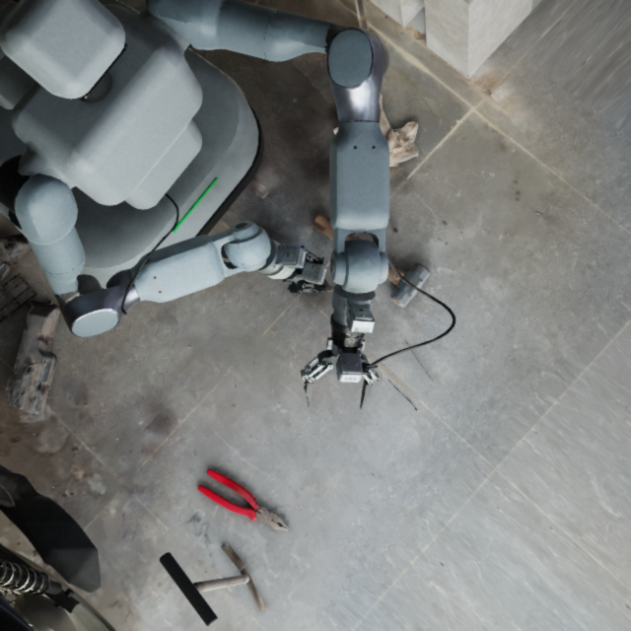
Report the depth value at the spot at (x=159, y=162). Answer in m. Digits only.
1.99
Where along the depth axis is the red handled pliers @ (x=253, y=515), counting from the camera, in m? Digits only.
2.35
depth from camera for the spot at (x=174, y=286)
Answer in m. Digits only.
2.10
How far back from the lens is the rough elongated block @ (x=34, y=359), in m? Digits only.
2.47
Depth estimate for the spot at (x=62, y=159), please. Answer in m. Digits only.
1.76
Which sits closer to the camera, the spot at (x=381, y=104) or the spot at (x=347, y=142), in this frame?
spot at (x=347, y=142)
